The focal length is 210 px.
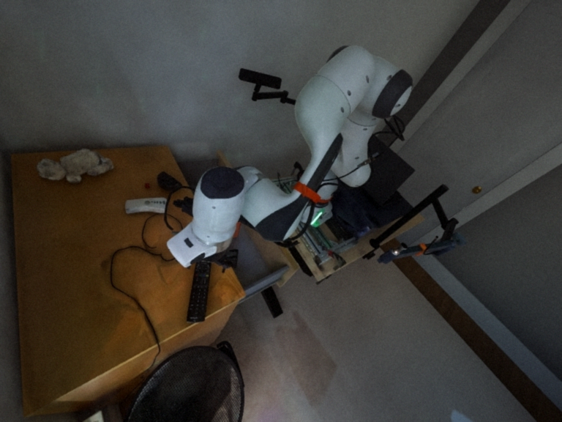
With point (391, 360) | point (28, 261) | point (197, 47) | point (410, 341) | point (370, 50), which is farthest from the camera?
point (410, 341)

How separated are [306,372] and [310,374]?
0.030 m

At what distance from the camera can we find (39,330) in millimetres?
491

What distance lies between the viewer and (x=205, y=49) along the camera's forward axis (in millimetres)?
859

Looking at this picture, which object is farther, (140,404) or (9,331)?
(140,404)

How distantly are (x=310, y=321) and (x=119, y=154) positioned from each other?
1476 mm

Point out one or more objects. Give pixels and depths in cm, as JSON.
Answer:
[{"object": "white teddy bear", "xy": [87, 159], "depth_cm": 73.8}, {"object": "white remote control", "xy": [155, 202], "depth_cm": 76.7}, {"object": "black remote control", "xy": [197, 305], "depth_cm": 61.0}, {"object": "black half-moon-shaped gadget", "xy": [163, 181], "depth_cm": 83.2}]

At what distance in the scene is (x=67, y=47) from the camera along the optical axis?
659 millimetres

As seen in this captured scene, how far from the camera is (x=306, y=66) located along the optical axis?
3.850 ft

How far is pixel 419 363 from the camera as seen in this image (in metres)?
1.579

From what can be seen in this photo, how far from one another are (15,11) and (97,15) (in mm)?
182

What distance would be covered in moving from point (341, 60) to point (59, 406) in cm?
98.0

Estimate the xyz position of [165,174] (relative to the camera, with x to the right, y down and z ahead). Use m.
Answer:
(-0.466, -0.147, 0.857)

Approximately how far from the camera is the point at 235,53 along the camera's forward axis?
92.9 centimetres

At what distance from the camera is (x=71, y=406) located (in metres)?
0.548

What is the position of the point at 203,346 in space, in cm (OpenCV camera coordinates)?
(-29.4, 51.2, 80.0)

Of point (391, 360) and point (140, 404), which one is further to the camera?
point (391, 360)

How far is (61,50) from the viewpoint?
0.659 metres
